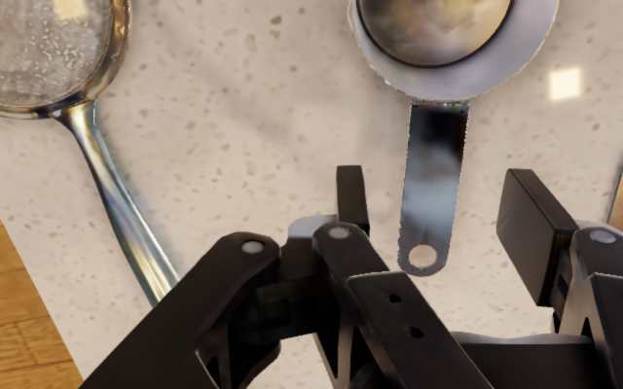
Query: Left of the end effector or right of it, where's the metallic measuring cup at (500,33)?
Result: Right
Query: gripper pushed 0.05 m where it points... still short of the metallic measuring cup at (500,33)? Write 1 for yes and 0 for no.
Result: 0
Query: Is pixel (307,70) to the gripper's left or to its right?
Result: Left
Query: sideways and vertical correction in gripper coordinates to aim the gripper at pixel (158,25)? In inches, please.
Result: 3.3 in to the left / 1.6 in up
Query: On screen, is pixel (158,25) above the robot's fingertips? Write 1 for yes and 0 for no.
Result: 1
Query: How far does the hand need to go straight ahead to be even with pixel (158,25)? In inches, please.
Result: Around 1.5 in
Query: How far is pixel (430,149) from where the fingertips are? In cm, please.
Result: Around 1.6 cm
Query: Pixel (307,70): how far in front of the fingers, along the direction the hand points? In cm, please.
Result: Around 3.8 cm
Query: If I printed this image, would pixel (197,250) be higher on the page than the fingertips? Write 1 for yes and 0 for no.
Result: 0
